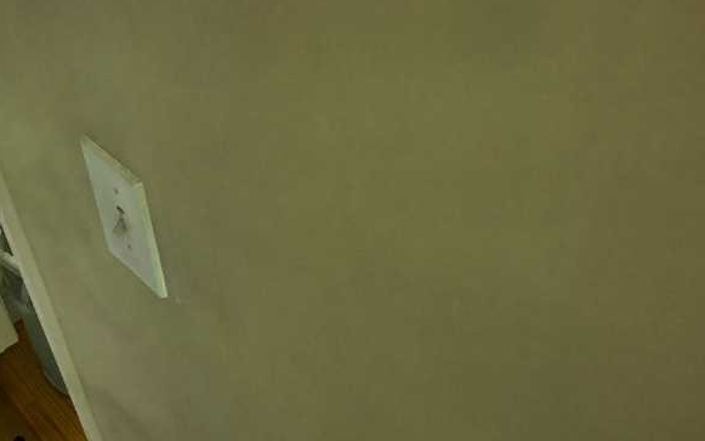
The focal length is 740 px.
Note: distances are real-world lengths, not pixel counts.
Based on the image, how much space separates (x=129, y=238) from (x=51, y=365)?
1.537 meters

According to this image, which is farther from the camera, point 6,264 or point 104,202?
point 6,264

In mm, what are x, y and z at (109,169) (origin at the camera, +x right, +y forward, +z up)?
(-186, 551, 38)

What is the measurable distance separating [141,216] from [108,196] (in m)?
0.053

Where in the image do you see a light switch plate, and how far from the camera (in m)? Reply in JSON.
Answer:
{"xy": [118, 181], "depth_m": 0.551}

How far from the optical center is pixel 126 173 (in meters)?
0.536

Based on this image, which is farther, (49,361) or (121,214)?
(49,361)

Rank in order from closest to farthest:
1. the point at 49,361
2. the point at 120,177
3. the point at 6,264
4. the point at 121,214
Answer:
1. the point at 120,177
2. the point at 121,214
3. the point at 6,264
4. the point at 49,361

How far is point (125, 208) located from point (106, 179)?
1.06 inches

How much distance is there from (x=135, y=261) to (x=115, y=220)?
0.128 feet

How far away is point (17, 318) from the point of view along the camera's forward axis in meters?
2.191

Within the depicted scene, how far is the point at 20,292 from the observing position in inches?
71.73

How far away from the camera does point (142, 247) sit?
0.583m

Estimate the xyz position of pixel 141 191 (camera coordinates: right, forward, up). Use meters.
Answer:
(-0.157, 0.534, 0.021)

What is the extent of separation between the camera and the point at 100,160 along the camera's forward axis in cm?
55.6

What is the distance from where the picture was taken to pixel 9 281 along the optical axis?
1829 mm

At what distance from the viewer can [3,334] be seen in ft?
6.841

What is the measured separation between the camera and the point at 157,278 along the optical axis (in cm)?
59.4
